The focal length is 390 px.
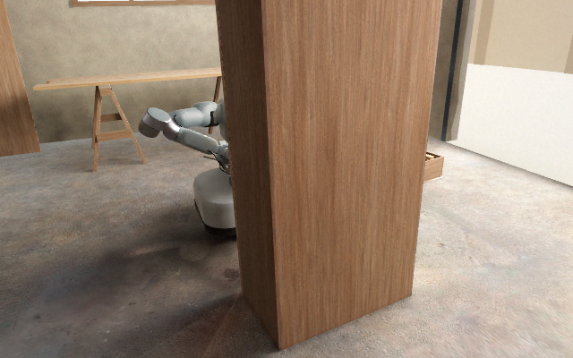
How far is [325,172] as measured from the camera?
4.204ft

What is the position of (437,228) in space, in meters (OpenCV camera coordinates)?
(0.882, 0.290, 2.256)

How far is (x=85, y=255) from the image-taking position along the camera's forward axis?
6.909ft

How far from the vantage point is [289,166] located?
47.65 inches

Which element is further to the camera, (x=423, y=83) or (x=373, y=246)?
(x=373, y=246)

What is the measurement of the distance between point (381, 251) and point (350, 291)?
20.1 cm

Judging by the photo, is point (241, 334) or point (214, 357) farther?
point (241, 334)

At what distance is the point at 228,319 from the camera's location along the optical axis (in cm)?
161.0

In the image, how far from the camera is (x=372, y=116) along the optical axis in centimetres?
129.5

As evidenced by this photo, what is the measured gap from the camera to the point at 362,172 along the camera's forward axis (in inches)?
53.32

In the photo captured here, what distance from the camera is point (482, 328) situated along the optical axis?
1526 millimetres

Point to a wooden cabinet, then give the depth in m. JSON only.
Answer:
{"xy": [320, 212], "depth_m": 1.325}

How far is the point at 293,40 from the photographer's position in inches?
42.58

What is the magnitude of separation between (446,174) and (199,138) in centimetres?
213.6

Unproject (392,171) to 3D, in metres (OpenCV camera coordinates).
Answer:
(0.390, -0.028, 1.421)

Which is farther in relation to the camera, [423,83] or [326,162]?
[423,83]

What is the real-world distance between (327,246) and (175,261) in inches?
38.70

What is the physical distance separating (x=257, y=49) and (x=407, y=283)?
3.851ft
